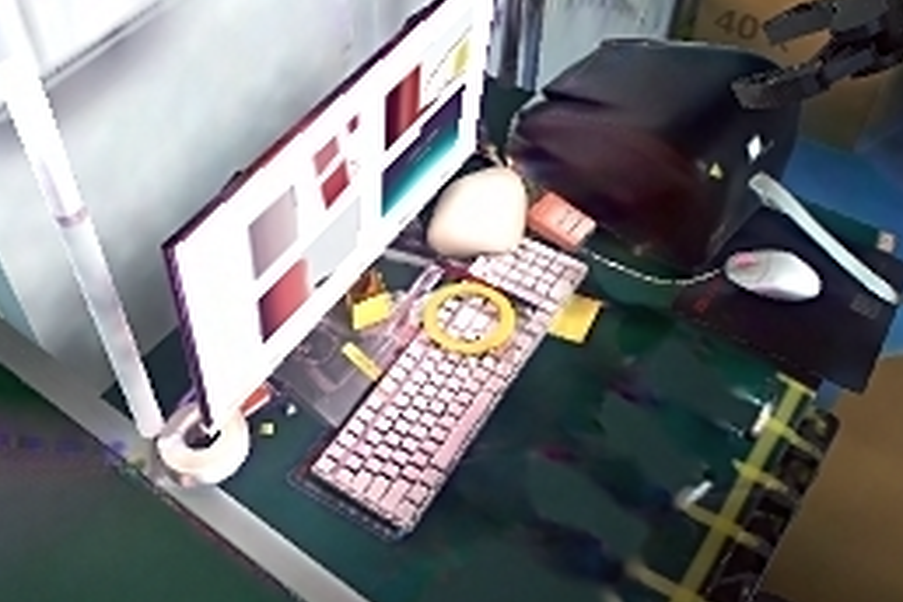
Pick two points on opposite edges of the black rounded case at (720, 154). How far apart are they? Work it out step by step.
Real span ~ 27.8 cm
Endpoints: (702, 265), (738, 49)
Span in pixels = sqrt((738 - 702)**2 + (265 - 49)**2) = 219 px
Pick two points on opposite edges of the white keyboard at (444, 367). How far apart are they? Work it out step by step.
Real span ~ 12.2 cm
Endpoints: (410, 343), (496, 403)
Span in pixels = sqrt((496 - 410)**2 + (403 - 343)**2) = 105 px
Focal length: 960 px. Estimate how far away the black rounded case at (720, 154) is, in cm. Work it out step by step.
Depth = focal length * real span / span in pixels = 960 * 27.8 / 219 = 121.9 cm
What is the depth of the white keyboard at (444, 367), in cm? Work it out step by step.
Depth = focal length * real span / span in pixels = 960 * 12.2 / 105 = 111.5 cm
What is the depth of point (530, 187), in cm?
132.4
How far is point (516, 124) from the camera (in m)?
1.271
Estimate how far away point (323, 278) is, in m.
1.067
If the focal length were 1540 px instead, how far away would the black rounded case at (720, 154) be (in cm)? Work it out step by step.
Depth = focal length * real span / span in pixels = 1540 * 27.8 / 219 = 195.5 cm
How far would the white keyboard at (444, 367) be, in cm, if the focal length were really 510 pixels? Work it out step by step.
Depth = focal length * real span / span in pixels = 510 * 12.2 / 105 = 59.3 cm
